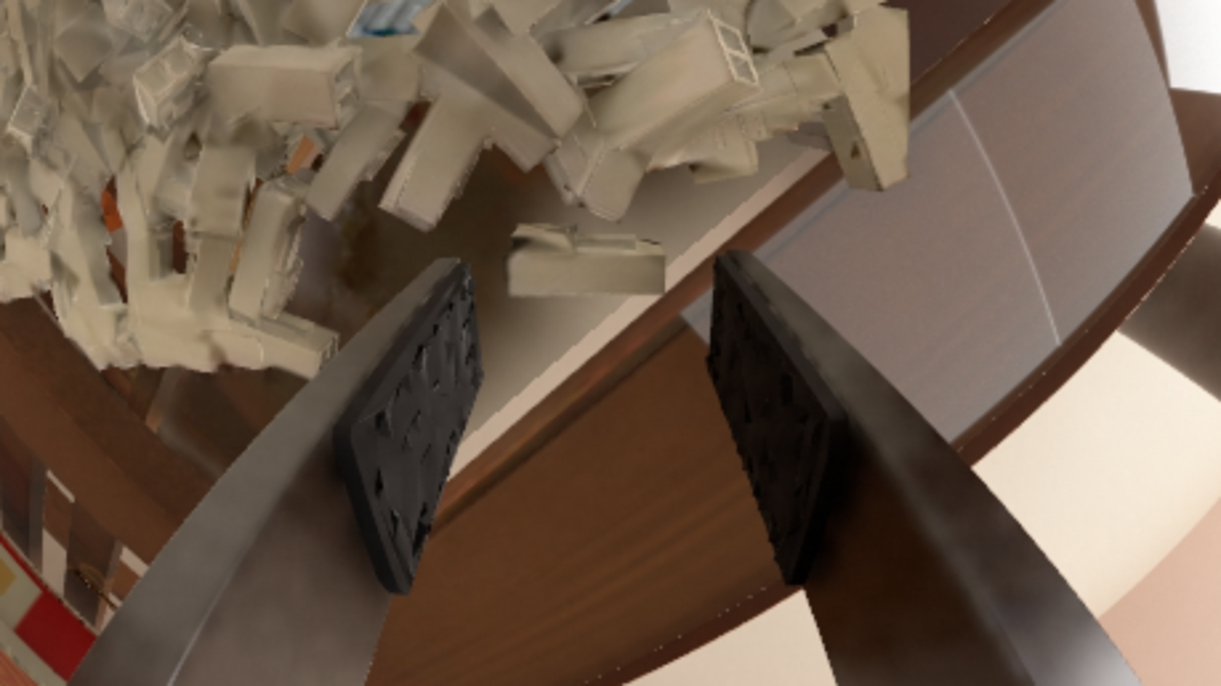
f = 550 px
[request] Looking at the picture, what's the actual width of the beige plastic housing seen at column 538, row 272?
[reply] about 0.4 inches
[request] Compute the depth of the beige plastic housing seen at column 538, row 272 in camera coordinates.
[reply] about 3.7 inches
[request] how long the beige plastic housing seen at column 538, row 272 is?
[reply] about 1.1 inches
